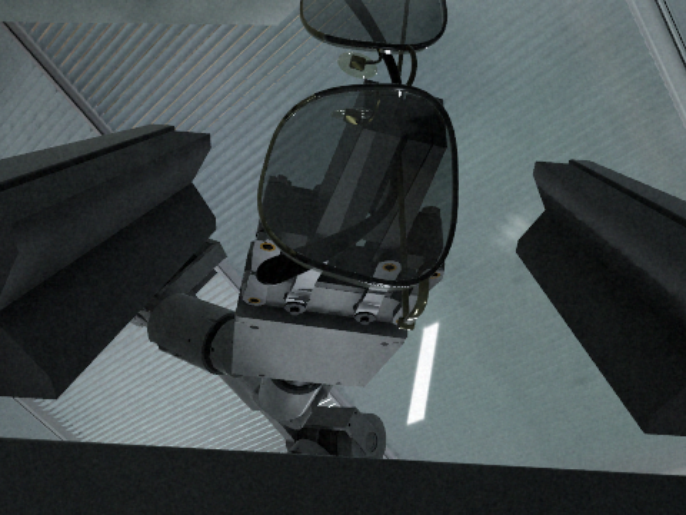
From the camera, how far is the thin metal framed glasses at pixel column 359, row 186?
The thin metal framed glasses at pixel column 359, row 186 sits about 0.106 metres away.

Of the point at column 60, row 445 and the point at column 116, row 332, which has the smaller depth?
Closer: the point at column 60, row 445

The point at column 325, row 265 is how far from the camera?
I'd estimate 0.100 metres.

